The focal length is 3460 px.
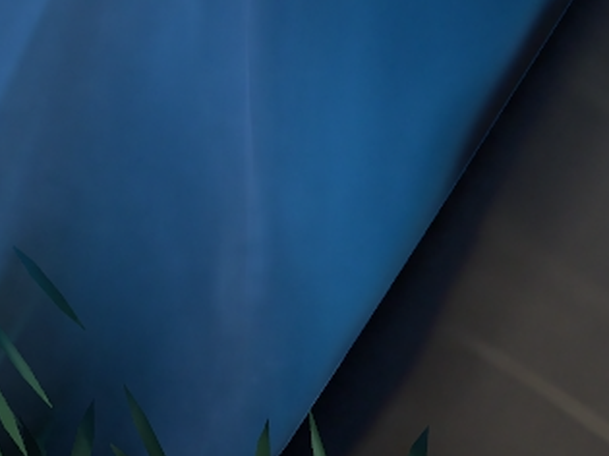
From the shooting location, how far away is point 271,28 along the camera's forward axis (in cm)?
74.0

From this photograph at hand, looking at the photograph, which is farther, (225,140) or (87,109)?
(225,140)

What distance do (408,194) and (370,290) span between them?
1.04 inches

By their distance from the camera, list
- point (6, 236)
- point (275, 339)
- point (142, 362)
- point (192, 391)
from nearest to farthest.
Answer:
point (6, 236) < point (142, 362) < point (192, 391) < point (275, 339)

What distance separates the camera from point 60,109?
0.507 metres

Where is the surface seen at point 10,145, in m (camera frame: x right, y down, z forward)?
(-0.041, -0.011, 0.477)

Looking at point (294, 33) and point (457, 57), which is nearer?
point (294, 33)

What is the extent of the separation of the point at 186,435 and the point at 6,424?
0.152 meters

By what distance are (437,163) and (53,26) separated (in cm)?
35.6

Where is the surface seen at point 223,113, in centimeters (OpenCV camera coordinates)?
(-1.5, -2.1, 62.6)

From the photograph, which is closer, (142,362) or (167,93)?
(167,93)

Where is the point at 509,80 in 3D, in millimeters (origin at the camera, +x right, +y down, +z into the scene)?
(49, -36, 834)

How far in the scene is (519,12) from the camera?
2.746 feet

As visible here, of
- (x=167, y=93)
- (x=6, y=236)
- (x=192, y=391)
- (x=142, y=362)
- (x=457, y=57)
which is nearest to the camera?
(x=6, y=236)

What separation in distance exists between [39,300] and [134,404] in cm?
4.0

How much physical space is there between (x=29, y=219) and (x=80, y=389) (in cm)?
8.6

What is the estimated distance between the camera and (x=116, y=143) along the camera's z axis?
1.841 feet

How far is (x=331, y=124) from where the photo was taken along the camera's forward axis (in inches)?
30.61

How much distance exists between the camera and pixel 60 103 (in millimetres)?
505

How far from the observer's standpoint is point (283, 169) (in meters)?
0.751

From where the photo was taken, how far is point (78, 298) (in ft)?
1.906

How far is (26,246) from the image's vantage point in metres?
0.533

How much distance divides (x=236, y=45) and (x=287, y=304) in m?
0.140
